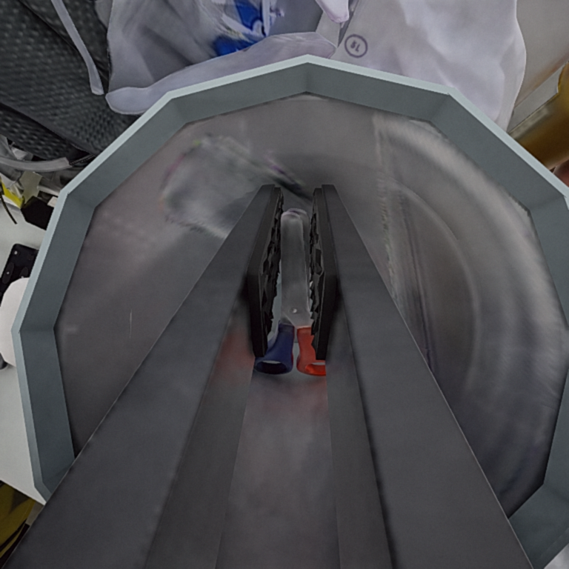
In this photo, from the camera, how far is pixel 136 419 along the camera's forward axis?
2.3 cm

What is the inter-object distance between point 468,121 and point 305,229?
0.135 ft

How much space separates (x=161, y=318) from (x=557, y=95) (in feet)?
1.092

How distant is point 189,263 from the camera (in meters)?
0.097

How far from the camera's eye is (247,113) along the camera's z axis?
5.4 centimetres

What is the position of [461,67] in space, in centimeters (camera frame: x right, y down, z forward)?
(12.2, -15.0, 18.4)

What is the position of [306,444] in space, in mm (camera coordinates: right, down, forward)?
(8, 58, 96)

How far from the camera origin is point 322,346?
0.053 metres

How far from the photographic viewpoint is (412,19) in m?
0.178

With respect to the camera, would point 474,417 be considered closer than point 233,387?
No

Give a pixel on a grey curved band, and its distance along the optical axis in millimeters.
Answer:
(48, 165), 217 millimeters

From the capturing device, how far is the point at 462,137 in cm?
4.7

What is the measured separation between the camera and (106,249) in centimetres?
5.7

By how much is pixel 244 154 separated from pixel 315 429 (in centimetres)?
10.3

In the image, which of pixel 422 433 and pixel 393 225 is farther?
pixel 393 225

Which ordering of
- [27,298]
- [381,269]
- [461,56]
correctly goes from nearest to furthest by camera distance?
[27,298]
[381,269]
[461,56]

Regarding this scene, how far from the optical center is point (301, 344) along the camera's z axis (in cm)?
13.2

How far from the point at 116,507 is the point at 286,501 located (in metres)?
0.065
